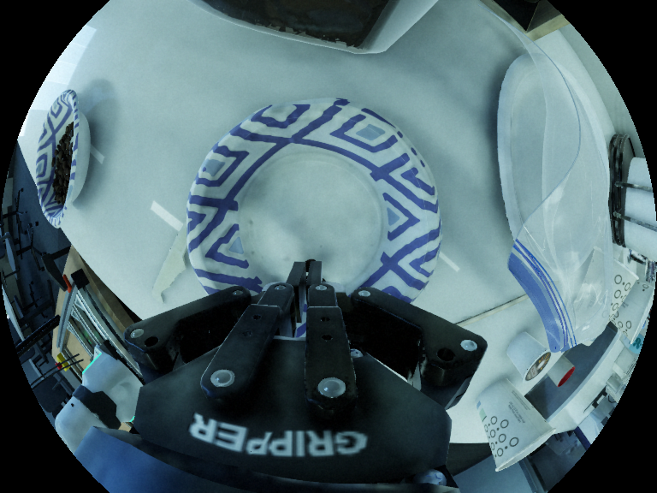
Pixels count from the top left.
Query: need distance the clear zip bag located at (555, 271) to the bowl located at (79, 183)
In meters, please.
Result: 0.410
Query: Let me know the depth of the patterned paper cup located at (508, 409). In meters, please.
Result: 0.161
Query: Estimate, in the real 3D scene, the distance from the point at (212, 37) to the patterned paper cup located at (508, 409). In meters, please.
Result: 0.481
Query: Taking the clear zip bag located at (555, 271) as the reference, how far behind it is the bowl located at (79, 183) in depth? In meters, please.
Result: 0.028
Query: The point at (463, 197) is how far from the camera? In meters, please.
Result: 0.146
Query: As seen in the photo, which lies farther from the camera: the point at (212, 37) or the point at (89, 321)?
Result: point at (89, 321)
